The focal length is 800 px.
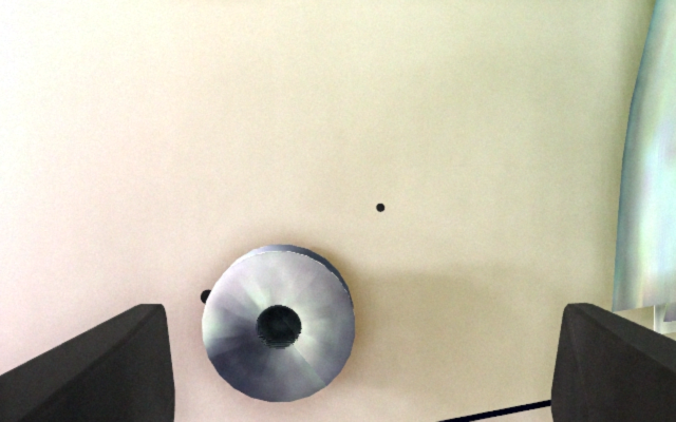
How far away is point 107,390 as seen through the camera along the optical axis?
0.065 m

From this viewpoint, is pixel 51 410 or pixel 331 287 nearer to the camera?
pixel 51 410

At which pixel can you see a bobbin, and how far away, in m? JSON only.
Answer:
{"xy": [283, 319], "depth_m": 0.112}

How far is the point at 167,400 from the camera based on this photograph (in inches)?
3.43

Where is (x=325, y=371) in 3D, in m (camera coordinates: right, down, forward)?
(-0.002, 0.021, 0.107)

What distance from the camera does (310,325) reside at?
4.18 inches

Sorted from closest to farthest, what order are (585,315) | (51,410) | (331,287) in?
(51,410)
(585,315)
(331,287)

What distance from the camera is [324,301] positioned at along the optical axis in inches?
4.17

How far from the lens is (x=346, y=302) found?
106 millimetres

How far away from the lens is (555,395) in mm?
90

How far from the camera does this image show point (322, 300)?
0.106m

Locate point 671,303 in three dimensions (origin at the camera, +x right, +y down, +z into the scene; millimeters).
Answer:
(47, 13, 112)

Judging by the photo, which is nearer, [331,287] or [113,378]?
[113,378]

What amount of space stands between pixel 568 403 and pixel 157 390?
0.043 m

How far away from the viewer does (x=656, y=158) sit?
0.110 m
